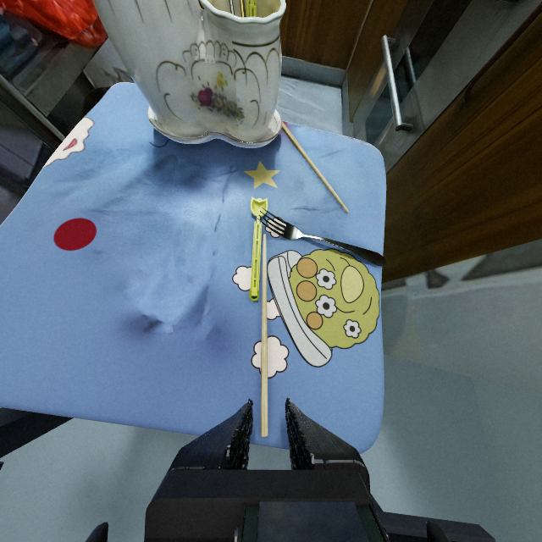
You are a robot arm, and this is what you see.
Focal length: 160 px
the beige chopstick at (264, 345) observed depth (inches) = 7.0
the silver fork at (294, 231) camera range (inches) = 9.0
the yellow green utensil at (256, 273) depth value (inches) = 8.0
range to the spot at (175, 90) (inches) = 7.3
